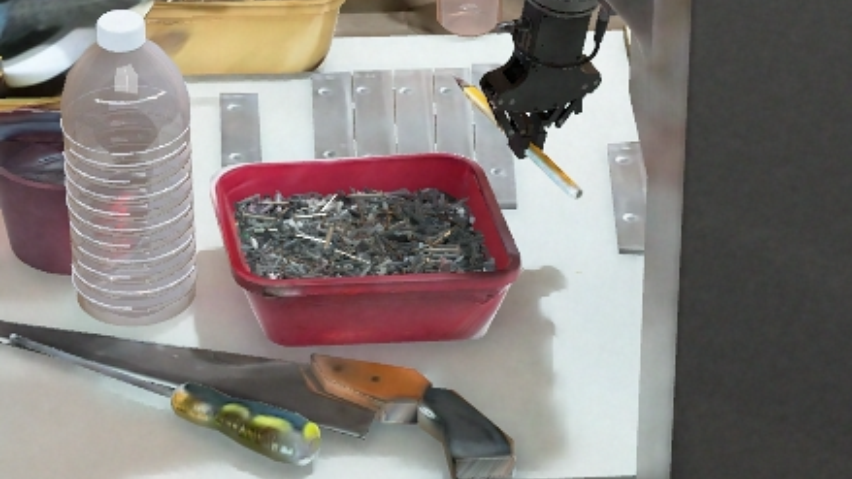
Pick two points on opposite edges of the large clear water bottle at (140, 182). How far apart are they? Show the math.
Physical size ≈ 8.8 cm
Edges: (66, 185), (191, 180)
Size in pixels = sqrt((191 - 66)^2 + (185 - 180)^2) = 125 px
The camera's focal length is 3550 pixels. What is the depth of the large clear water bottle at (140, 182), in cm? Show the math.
Depth = focal length * physical size / size in pixels = 3550 * 8.8 / 125 = 249.9 cm
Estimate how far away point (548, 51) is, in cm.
250.6
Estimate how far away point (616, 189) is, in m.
2.715
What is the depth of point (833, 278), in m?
2.046
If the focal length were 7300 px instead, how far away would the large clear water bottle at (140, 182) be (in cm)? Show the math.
Depth = focal length * physical size / size in pixels = 7300 * 8.8 / 125 = 513.9 cm
